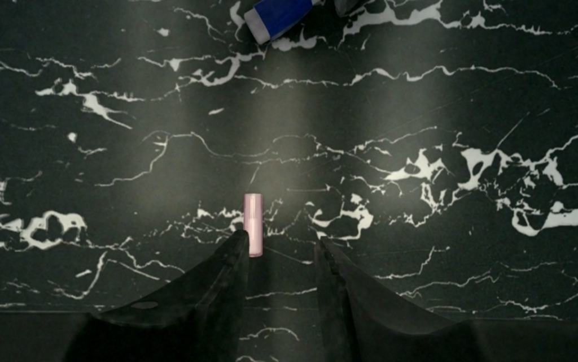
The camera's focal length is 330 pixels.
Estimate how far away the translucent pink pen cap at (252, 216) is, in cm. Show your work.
Physical span: about 4.0 cm
Edge pixels: (252, 193), (252, 256)
Span in pixels = 256 - 193 = 63 px
Depth = focal length * physical span / span in pixels = 330 * 4.0 / 63 = 21.0 cm
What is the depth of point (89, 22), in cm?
21.3
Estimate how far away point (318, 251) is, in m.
0.135
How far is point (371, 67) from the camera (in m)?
0.215
